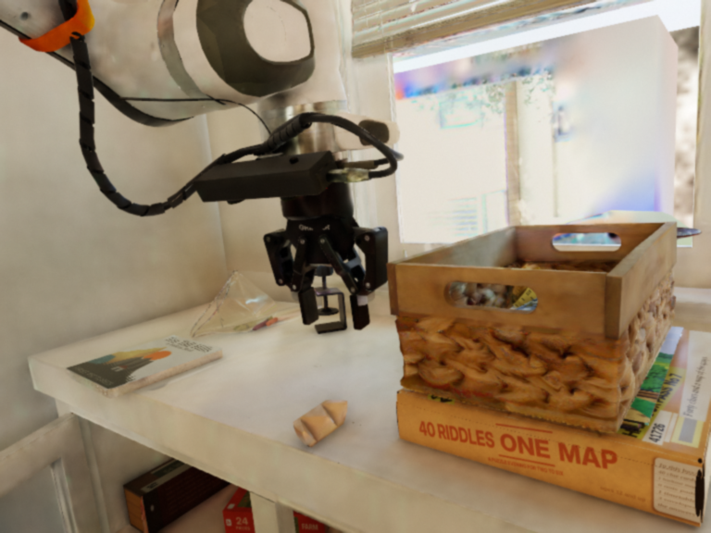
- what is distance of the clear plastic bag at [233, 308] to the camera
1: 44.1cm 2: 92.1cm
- 2: 92.1cm
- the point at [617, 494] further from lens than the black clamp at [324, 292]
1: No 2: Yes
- 1: No
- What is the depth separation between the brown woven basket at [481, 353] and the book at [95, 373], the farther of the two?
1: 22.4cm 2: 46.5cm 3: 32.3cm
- 3: 32.3cm
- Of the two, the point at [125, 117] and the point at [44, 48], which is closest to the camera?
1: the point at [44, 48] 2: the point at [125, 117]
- 1: the point at [44, 48]
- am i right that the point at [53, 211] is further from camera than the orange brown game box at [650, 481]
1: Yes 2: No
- 1: Yes
